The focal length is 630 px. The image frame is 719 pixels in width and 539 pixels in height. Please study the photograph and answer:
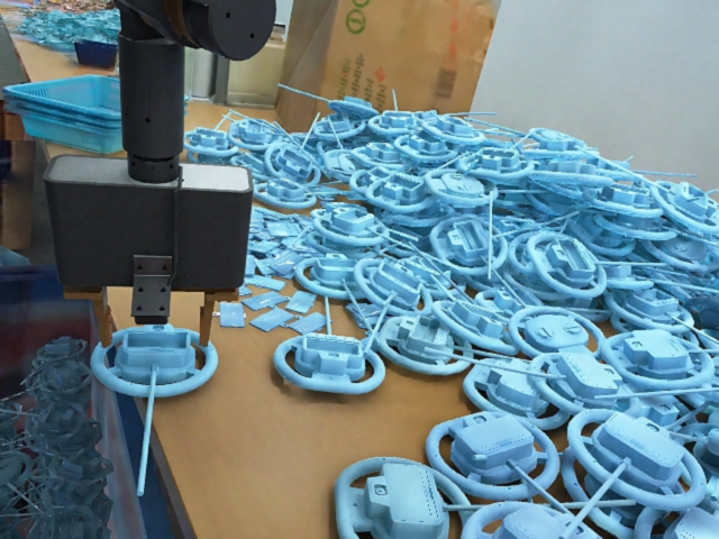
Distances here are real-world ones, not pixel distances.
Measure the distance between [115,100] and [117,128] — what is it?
27.7 cm

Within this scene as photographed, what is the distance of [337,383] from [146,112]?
27.3cm

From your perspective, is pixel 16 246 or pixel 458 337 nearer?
pixel 458 337

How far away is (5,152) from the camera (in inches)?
85.20

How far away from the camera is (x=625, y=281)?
76.4cm

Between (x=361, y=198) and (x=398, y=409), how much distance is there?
19.23 inches

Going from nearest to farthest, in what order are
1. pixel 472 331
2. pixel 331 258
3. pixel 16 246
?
pixel 472 331 → pixel 331 258 → pixel 16 246

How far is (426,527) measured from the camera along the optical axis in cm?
40.8

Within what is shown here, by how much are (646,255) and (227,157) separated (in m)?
0.70

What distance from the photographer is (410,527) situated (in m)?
0.41

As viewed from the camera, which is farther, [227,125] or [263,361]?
[227,125]

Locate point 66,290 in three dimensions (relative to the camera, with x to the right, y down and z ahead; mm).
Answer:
(-225, 16, 483)

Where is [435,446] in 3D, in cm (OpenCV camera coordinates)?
(6.1, 14.3, 50.8)

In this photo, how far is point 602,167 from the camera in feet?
2.91

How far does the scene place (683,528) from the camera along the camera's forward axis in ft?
1.41

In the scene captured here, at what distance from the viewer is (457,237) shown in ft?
2.70

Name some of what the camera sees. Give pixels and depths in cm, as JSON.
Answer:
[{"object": "blue wheel housing", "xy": [513, 456], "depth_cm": 48.8}]

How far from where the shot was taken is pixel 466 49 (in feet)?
4.30
